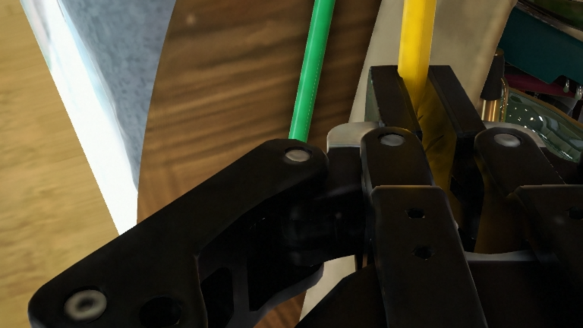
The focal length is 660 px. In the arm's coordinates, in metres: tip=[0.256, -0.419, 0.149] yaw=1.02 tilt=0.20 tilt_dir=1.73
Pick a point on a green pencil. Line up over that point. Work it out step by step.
Green pencil: pixel (310, 76)
Spot straight below the gripper: (309, 7)
Offset right in the image ≈ 0.000 m
Offset up in the image ≈ -0.028 m
Image right, in the arm's axes = (cos(yaw), sin(yaw)) = (cos(1.02), sin(1.02)) = (0.523, 0.852)
Image up, in the arm's axes = (-sin(yaw), cos(yaw)) = (-0.852, 0.523)
Move = offset right · image right + offset up · image up = 0.000 · (0.523, 0.852) + (-0.028) · (-0.852, 0.523) = (0.024, -0.015) m
Goal = tip + move = (0.256, -0.419) + (0.024, -0.015) = (0.280, -0.434) m
Distance to move = √(0.024² + (-0.015)²) = 0.028 m
Lined up to begin with (within 0.02 m)? 0.028 ≥ 0.02, so no
